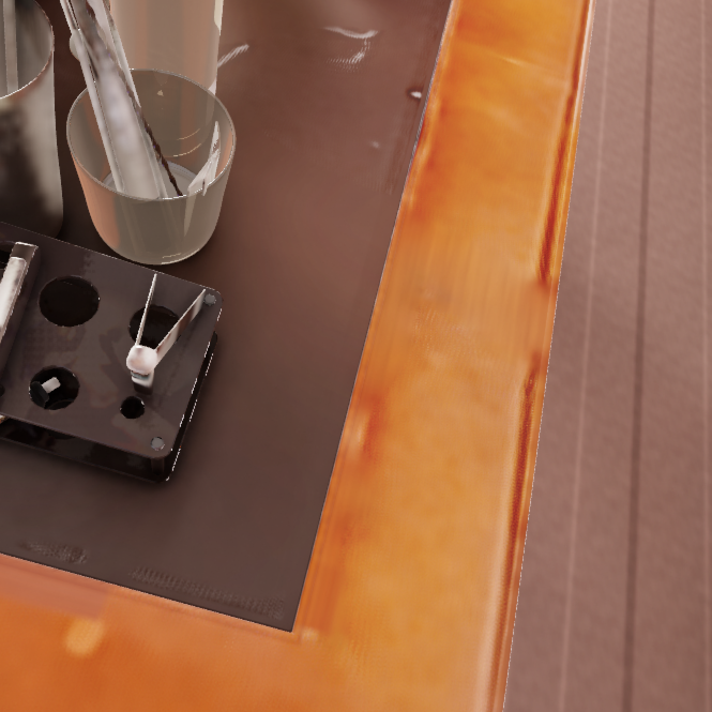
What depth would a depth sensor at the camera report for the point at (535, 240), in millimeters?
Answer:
646
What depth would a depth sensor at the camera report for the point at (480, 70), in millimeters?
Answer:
713
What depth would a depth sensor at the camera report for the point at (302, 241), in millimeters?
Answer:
601
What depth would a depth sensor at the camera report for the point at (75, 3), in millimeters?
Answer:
466
